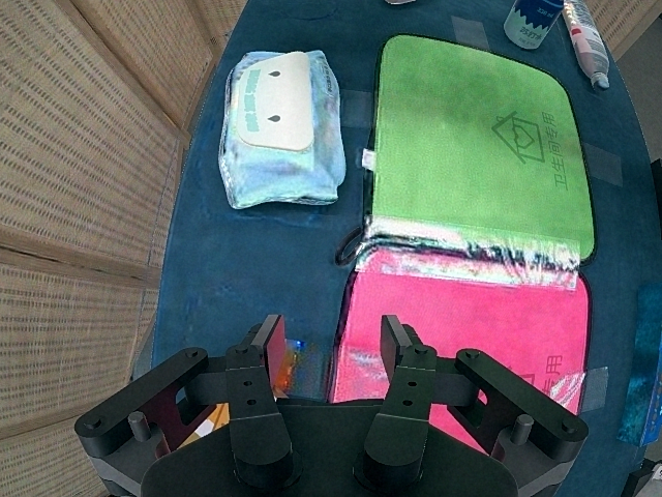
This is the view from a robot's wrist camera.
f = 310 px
Q1. How far is the light blue wet wipes pack laterally from where the fingertips are? Roughly is fine.
A1. Left 5 centimeters.

Q2. Looking at the image, does the green mat at column 477, row 168 sit to the right of the end effector? Write 1 for yes and 0 for no.
A2. 1

Q3. how far till the fingertips are even with the light blue wet wipes pack
Roughly is fine.
A3. 14 centimeters.

Q4. What is the two-direction offset between the gripper axis and pixel column 312, row 145? Roughly is fine.
A4. Left 2 centimeters; up 11 centimeters.

